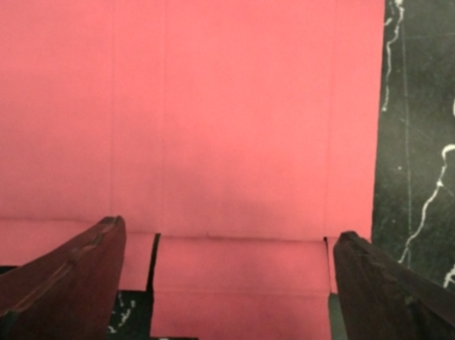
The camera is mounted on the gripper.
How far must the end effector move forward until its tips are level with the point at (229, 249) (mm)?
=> about 25 mm
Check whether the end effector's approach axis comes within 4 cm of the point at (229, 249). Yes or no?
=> no
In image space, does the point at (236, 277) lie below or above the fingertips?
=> below
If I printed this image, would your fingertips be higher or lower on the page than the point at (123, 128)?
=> lower
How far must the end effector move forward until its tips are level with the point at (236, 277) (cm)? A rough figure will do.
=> about 1 cm
